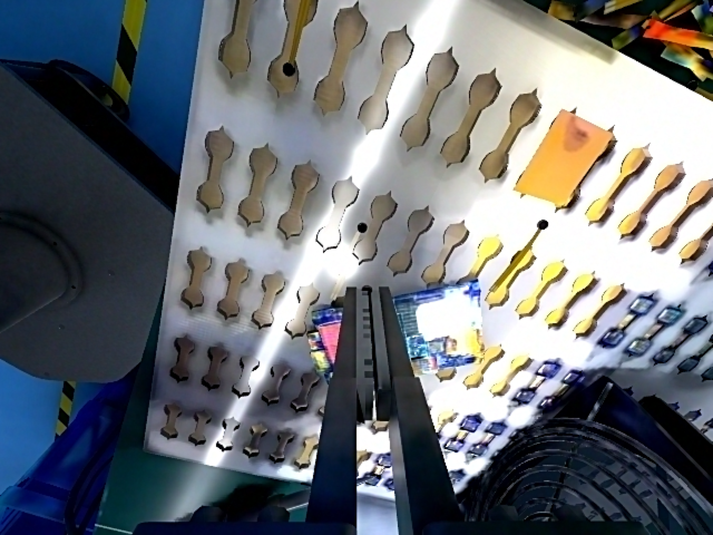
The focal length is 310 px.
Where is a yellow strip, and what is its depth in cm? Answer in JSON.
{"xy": [545, 224], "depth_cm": 11.6}
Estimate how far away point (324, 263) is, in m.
0.12
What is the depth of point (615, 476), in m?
0.12
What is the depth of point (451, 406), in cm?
16.1
